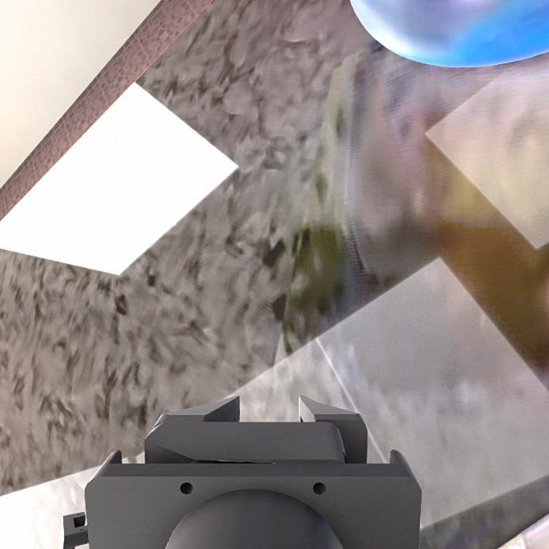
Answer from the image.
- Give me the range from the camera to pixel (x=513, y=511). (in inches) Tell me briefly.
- From the viewpoint of this photo, pixel (x=513, y=511) is 8 inches away.
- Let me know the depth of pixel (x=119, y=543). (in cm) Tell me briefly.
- The estimated depth of pixel (x=119, y=543) from the camera is 11 centimetres.
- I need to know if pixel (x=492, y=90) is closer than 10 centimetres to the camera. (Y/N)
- N.
